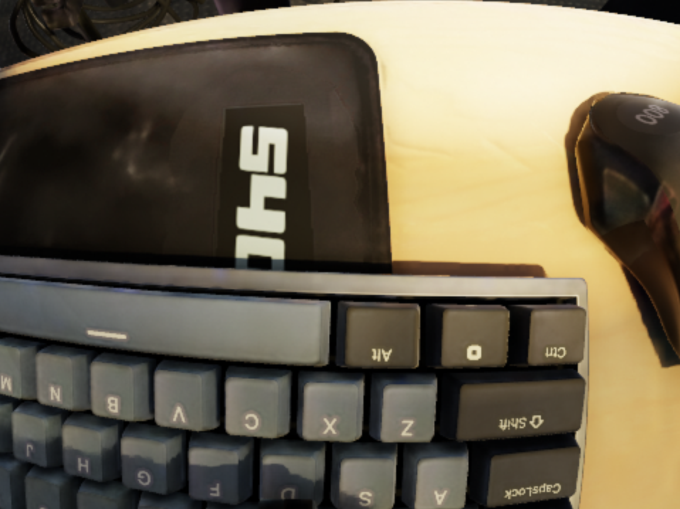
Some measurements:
The Euclidean distance from the surface at x=240, y=508 to the surface at x=225, y=263 measures 73 millimeters.
Weighing the surface at x=225, y=263 against the surface at x=240, y=508 for camera distance, the nearer is the surface at x=240, y=508.
From the viewpoint of this photo, the surface at x=0, y=165 is 142 millimeters away.
The z-distance from the camera to the surface at x=534, y=343 is 109 millimeters.
